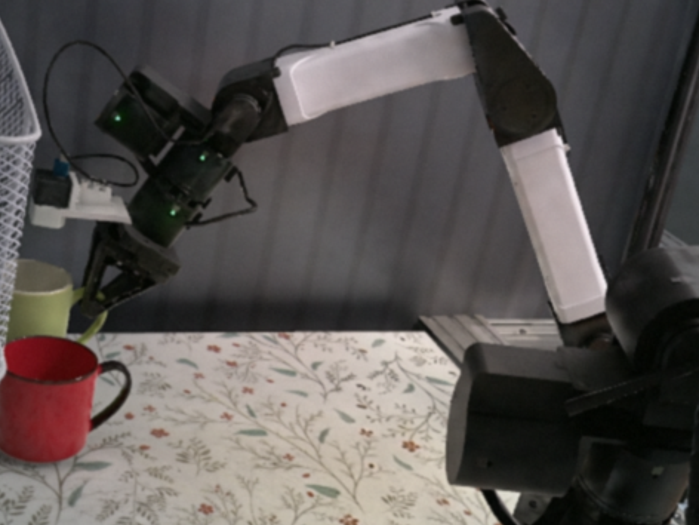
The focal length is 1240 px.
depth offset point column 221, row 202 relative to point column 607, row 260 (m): -0.25
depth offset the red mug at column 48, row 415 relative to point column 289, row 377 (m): -0.27
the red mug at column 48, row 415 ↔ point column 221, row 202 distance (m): 0.39
